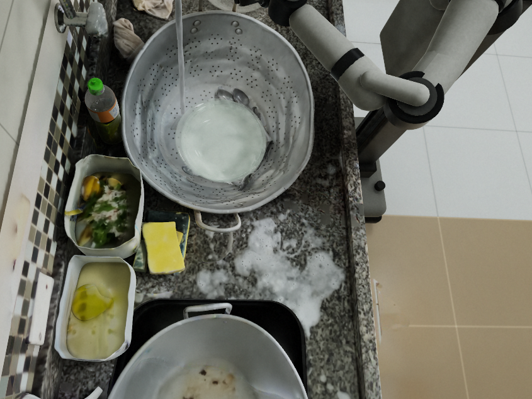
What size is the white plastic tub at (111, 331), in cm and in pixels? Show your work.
Actual size ~ 19.4 cm
Opposite edges: (90, 361), (99, 256)
Size in pixels = sqrt((99 - 90)**2 + (361 - 256)**2) = 105 px
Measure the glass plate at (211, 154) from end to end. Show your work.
Actual size ~ 22.3 cm
Opposite edges: (175, 139), (262, 139)
Size in pixels = 262 - 175 = 87 px
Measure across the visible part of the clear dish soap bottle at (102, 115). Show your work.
Actual size ~ 5.5 cm
Opposite edges: (93, 119), (118, 111)
Size in pixels = sqrt((118 - 93)**2 + (119 - 111)**2) = 26 px
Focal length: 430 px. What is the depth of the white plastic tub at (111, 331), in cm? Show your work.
Depth = focal length * actual size / size in pixels = 430 * 19.4 / 105 = 79.4 cm
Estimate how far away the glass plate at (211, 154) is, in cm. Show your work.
Depth = focal length * actual size / size in pixels = 430 * 22.3 / 87 = 110.2 cm
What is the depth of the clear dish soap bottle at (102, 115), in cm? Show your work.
Depth = focal length * actual size / size in pixels = 430 * 5.5 / 26 = 91.0 cm
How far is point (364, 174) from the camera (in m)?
1.82
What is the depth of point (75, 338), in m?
0.83
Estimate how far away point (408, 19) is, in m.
1.05
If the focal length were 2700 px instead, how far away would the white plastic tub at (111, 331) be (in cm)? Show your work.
Depth = focal length * actual size / size in pixels = 2700 * 19.4 / 105 = 498.9 cm
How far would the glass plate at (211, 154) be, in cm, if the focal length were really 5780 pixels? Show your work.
Depth = focal length * actual size / size in pixels = 5780 * 22.3 / 87 = 1481.5 cm
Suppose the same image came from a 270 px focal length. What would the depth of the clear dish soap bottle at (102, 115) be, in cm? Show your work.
Depth = focal length * actual size / size in pixels = 270 * 5.5 / 26 = 57.1 cm
